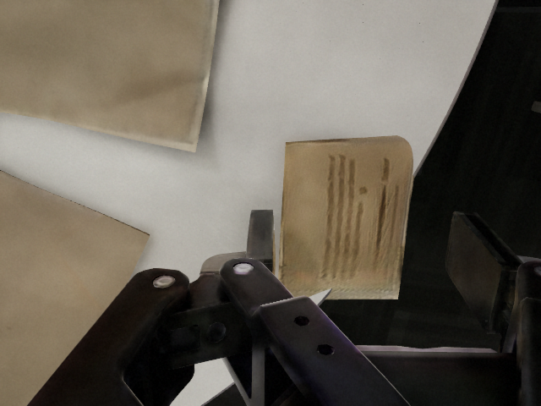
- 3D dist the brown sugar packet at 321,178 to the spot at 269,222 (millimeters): 34
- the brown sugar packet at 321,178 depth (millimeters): 175
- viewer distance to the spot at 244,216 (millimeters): 184
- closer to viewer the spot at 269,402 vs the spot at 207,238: spot at 269,402
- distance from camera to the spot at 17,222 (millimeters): 180
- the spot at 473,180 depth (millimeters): 950
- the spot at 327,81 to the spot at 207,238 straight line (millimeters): 72
